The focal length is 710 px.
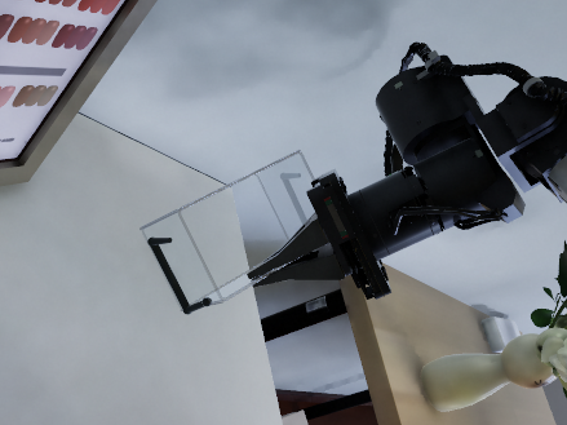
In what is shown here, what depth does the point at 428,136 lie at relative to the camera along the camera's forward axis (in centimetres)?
56.3

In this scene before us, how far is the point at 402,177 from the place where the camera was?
0.547 metres

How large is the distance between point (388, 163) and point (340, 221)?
0.164m

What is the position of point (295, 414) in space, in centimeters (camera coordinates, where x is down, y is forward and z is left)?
(56.6, 198.4, -3.3)

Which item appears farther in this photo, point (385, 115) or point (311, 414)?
point (311, 414)

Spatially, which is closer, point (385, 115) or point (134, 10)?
point (134, 10)

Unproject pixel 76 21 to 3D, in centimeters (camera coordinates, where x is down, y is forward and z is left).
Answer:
(-11.4, 42.4, 12.4)

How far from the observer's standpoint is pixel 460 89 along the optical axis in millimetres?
562

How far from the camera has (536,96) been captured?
498mm

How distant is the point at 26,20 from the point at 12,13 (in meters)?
0.012

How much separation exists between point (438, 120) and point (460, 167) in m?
0.045

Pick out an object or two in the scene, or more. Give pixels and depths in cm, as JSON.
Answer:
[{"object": "cream vase", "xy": [442, 380], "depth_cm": 110.8}]

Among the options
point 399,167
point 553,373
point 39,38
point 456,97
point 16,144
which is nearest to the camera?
point 39,38

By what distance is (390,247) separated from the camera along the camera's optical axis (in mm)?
549

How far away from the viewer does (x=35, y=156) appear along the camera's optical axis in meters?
0.499

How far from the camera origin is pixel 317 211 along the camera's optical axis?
536 mm

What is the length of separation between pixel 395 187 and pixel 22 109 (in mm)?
273

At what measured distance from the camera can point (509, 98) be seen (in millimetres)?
508
